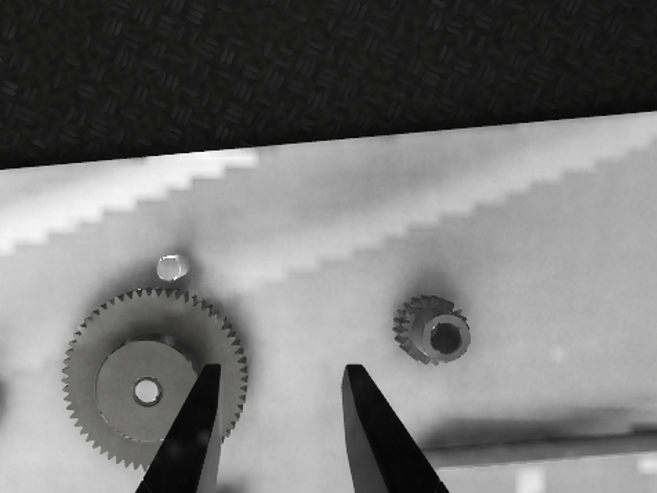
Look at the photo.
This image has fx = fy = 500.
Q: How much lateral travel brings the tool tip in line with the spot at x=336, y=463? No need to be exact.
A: right: 2 centimetres
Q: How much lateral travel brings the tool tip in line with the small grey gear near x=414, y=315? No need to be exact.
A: right: 5 centimetres
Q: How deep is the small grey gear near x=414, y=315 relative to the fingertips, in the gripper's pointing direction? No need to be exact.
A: 4 centimetres
